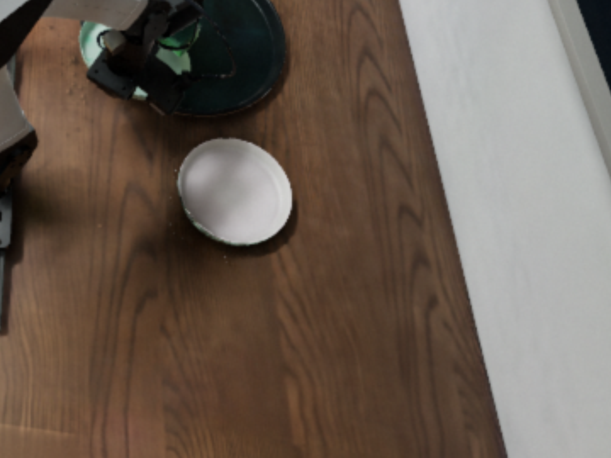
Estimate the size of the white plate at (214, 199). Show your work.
True size ~ 18.3 cm
Edge pixels: (193, 150), (275, 232)
Size in pixels = sqrt((275 - 193)**2 + (232 - 150)**2) = 116 px
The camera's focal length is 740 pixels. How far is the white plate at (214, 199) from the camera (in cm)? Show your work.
Depth = focal length * true size / size in pixels = 740 * 18.3 / 116 = 116.7 cm
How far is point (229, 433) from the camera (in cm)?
100.7
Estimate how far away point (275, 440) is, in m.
1.025
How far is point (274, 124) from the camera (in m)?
1.275
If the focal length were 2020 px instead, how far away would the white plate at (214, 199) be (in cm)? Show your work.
Depth = focal length * true size / size in pixels = 2020 * 18.3 / 116 = 318.7 cm
